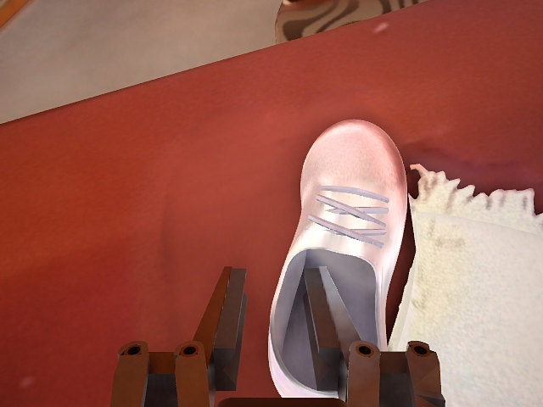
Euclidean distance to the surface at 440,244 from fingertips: 4.0 inches
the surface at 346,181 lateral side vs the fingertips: right
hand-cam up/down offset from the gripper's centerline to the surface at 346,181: up by 2.0 inches
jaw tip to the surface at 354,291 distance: 1.8 inches
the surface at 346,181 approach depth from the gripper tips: 0.9 inches
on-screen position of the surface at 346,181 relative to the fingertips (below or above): above
